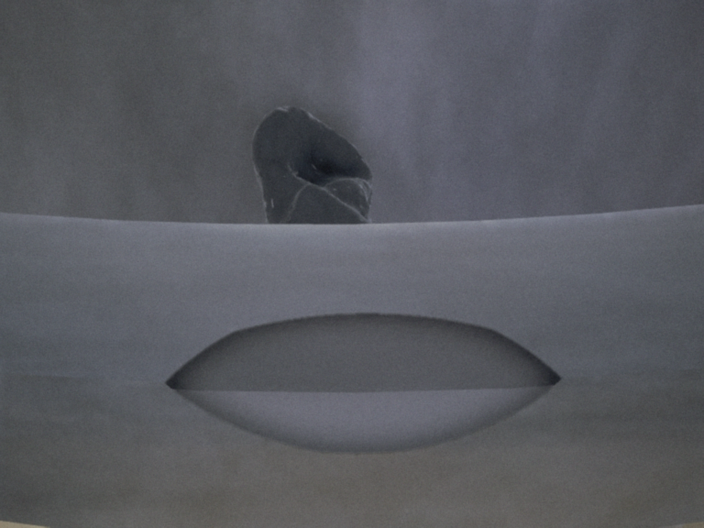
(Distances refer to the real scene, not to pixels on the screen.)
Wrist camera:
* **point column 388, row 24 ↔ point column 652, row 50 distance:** 0.098m.
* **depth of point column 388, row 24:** 0.213m.
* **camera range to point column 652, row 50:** 0.164m.
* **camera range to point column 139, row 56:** 0.187m.
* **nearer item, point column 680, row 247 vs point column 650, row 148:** Point column 680, row 247.
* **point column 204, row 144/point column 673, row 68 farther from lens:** Point column 204, row 144.
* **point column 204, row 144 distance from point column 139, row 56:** 0.044m.
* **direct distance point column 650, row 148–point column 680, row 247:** 0.178m.
